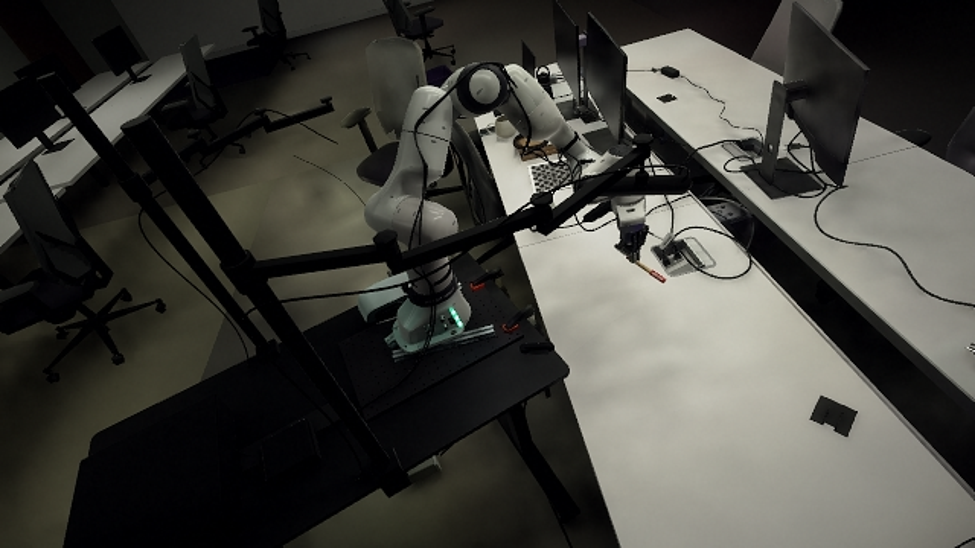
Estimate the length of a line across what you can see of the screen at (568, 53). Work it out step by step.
True span ≈ 52.1 cm
Endpoints: (562, 6), (578, 118)
Span in the image = sqrt((578 - 562)^2 + (118 - 6)^2) = 113 px
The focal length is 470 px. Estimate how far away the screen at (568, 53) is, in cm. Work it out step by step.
Distance = focal length * true span / span in the image = 470 * 52.1 / 113 = 216.7 cm
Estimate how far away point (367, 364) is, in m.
1.291
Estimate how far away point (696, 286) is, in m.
1.437
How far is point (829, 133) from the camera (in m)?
1.383
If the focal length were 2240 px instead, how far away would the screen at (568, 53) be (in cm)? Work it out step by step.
Distance = focal length * true span / span in the image = 2240 * 52.1 / 113 = 1032.8 cm
